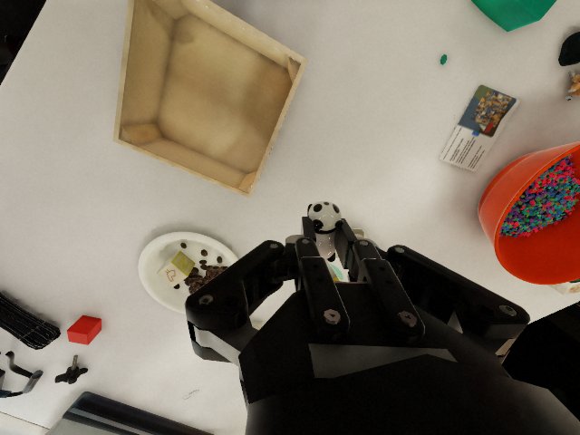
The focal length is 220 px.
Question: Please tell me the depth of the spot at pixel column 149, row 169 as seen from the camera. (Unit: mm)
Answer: It's 268 millimeters away.

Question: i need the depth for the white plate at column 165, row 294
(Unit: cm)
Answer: That's 33.8 centimeters.

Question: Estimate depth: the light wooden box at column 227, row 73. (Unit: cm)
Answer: About 22.4 centimeters from the camera.

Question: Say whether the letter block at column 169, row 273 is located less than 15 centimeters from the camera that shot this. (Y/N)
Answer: N

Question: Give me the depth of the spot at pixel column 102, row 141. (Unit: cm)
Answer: It's roughly 25.3 centimeters from the lens.

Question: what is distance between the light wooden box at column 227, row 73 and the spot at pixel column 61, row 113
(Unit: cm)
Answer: Looks like 18.9 centimeters.

